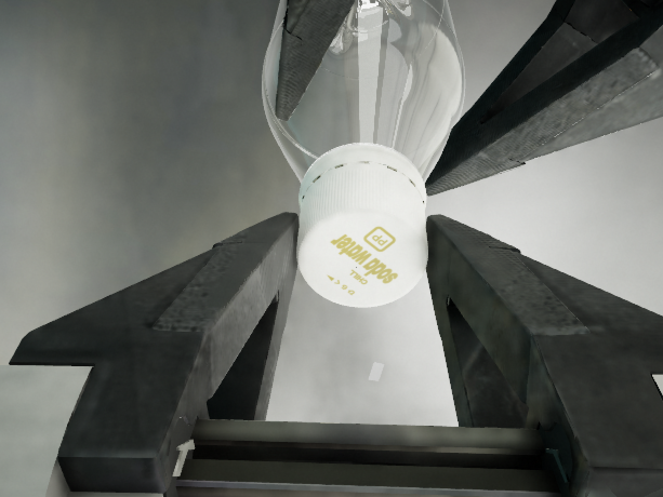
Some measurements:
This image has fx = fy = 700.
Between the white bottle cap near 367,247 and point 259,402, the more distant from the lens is the white bottle cap near 367,247.
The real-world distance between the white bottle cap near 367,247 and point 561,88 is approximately 2.4 inches.
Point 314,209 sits 6.2 inches from the camera.
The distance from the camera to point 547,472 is 3.3 inches.
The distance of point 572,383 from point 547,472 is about 0.4 inches.
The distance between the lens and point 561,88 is 6.6 inches.
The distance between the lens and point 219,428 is 3.5 inches.
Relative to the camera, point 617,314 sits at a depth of 3.8 inches.
